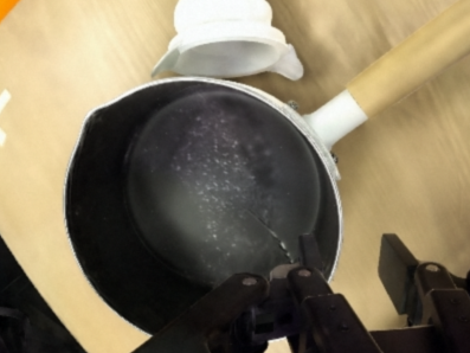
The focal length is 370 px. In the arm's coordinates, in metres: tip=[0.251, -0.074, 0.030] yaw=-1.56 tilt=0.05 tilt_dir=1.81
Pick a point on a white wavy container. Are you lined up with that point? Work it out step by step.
White wavy container: at (240, 14)
Where the gripper would land: (341, 236)
Offset right in the picture ≈ -0.054 m
Offset up in the picture ≈ 0.116 m
Picture right, in the arm's axes = (cos(yaw), sin(yaw)) = (cos(-1.56), sin(-1.56)) = (0.011, -1.000)
Picture up, in the arm's axes = (-sin(yaw), cos(yaw)) = (1.000, 0.011)
Move = offset right * picture right + offset up * picture up = -0.054 * (0.011, -1.000) + 0.116 * (1.000, 0.011) = (0.115, 0.055) m
Goal = tip + move = (0.251, -0.074) + (0.115, 0.055) = (0.366, -0.019) m
Distance to move = sqrt(0.115^2 + 0.055^2) = 0.127 m
Lined up (within 0.02 m)? 0.127 >= 0.02, so no
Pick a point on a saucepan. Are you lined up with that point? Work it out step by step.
Saucepan: at (149, 196)
Where the gripper would land: (341, 236)
Offset right in the picture ≈ -0.134 m
Offset up in the picture ≈ -0.002 m
Picture right, in the arm's axes = (cos(yaw), sin(yaw)) = (cos(-1.56), sin(-1.56)) = (0.011, -1.000)
Picture up, in the arm's axes = (-sin(yaw), cos(yaw)) = (1.000, 0.011)
Move = offset right * picture right + offset up * picture up = -0.134 * (0.011, -1.000) + (-0.002) * (1.000, 0.011) = (-0.003, 0.134) m
Goal = tip + move = (0.251, -0.074) + (-0.003, 0.134) = (0.248, 0.060) m
Distance to move = sqrt((-0.003)^2 + 0.134^2) = 0.134 m
Lined up (within 0.02 m)? 0.134 >= 0.02, so no
